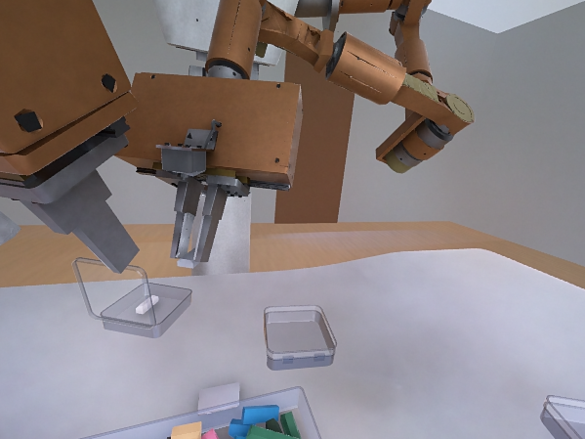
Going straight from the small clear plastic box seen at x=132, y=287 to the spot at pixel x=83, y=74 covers 15.3 centimetres.
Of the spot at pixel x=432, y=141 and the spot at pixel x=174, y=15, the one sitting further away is the spot at pixel x=174, y=15.
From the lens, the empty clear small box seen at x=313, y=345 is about 19.1 centimetres away.
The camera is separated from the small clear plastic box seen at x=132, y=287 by 18.1 centimetres.
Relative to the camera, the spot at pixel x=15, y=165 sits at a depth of 6.0 centimetres.
